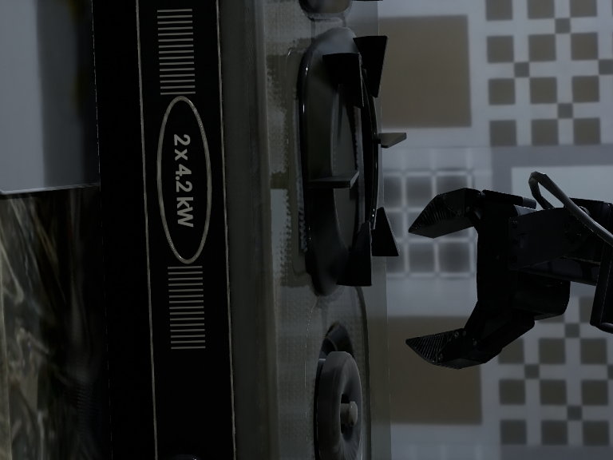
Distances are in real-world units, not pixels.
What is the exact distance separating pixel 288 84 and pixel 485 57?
1.467 ft

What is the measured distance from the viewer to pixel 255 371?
1551mm

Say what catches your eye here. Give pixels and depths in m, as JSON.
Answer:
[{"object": "black pan support", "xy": [326, 67], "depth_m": 1.658}, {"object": "burner cap", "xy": [343, 446], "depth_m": 1.736}]

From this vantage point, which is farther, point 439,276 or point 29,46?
point 439,276

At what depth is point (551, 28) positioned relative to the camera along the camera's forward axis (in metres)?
1.986

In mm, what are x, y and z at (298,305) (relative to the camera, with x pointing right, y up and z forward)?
(-7, -60, 1618)

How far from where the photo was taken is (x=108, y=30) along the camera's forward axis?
1.555m

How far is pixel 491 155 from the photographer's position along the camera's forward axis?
6.609ft

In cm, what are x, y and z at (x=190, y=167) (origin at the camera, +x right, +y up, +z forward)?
(-8.8, 4.7, 153.9)

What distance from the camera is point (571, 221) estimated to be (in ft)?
4.806

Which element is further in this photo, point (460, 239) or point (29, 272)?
point (460, 239)

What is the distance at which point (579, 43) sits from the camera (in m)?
1.981

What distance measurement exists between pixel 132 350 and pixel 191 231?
108mm

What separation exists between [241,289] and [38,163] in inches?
7.08

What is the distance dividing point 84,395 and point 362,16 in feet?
1.504

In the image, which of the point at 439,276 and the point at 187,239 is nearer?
the point at 187,239

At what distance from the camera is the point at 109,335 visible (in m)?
1.581

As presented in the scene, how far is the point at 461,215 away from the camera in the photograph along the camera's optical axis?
1630 mm
